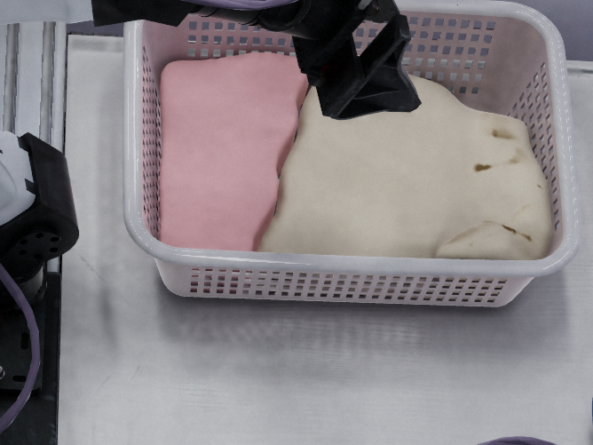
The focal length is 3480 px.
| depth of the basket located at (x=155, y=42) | 2.8 meters |
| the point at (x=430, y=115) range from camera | 2.8 meters |
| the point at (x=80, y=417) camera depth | 2.7 meters |
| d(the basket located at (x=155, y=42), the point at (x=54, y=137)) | 0.1 meters |
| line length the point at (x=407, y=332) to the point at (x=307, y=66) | 0.3 meters |
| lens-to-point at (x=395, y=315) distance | 2.8 meters |
